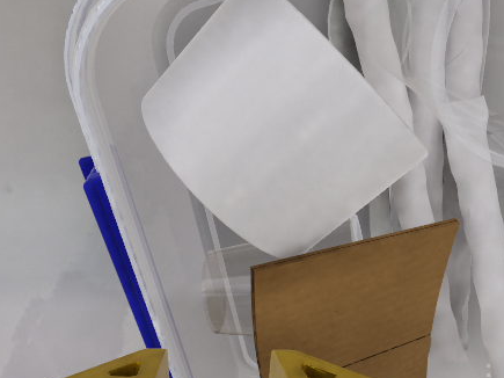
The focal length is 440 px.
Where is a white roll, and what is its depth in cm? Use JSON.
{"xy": [252, 164], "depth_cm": 9.4}
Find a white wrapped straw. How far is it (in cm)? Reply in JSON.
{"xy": [490, 230], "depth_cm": 13.3}
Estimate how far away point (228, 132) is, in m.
0.09
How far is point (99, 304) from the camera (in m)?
0.20
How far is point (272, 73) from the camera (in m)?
0.09
